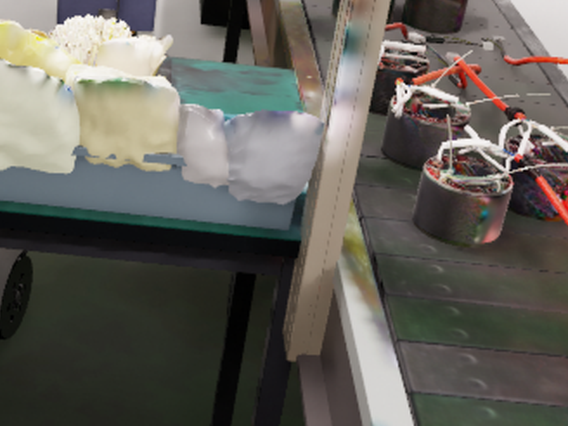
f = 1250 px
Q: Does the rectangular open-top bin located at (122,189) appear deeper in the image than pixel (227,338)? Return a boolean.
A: false
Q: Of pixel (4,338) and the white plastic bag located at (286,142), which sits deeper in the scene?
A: pixel (4,338)
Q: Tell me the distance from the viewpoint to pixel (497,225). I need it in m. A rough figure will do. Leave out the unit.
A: 1.6
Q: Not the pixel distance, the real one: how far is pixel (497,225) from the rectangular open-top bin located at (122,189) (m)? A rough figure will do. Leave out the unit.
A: 0.5
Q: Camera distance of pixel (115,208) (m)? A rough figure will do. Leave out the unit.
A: 1.6
